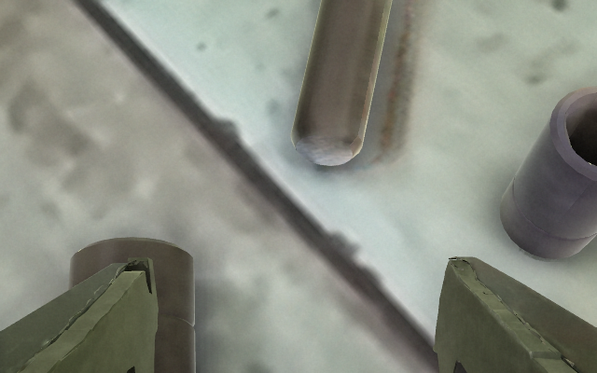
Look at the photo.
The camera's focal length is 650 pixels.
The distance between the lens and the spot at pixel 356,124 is thirteen centimetres.
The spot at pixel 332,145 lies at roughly thirteen centimetres from the camera.
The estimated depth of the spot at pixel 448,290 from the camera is eight centimetres.
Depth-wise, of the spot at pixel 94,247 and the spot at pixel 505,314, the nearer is the spot at pixel 505,314.
